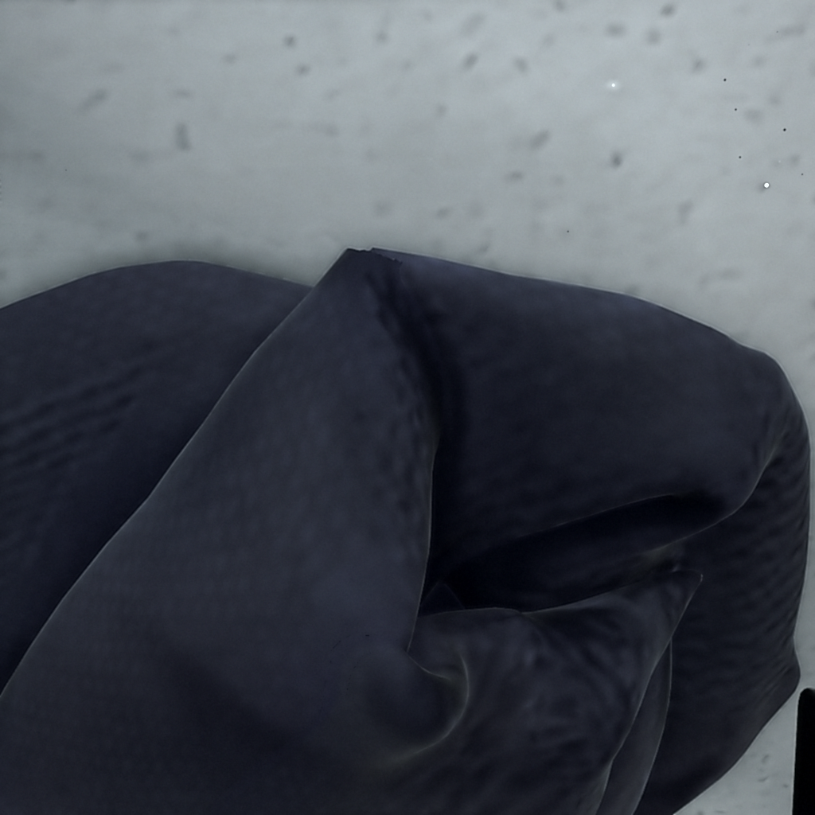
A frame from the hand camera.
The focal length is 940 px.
<question>I need to line up with point (660, 224). How far sideways? Tell me briefly.</question>
<answer>Best guess: 2.0 inches right.</answer>
<question>How far am I from point (771, 179), measured at the fingertips? Tell me briefly.</question>
<answer>roughly 4.7 inches</answer>
<question>Does point (699, 117) lie closer than 10 inches to the tips of the claw? Answer yes or no.</question>
<answer>yes</answer>
<question>Operator here: in the gripper camera, should I jog up or down to aim at point (660, 224)? Tell me briefly.</question>
<answer>Should be up.</answer>
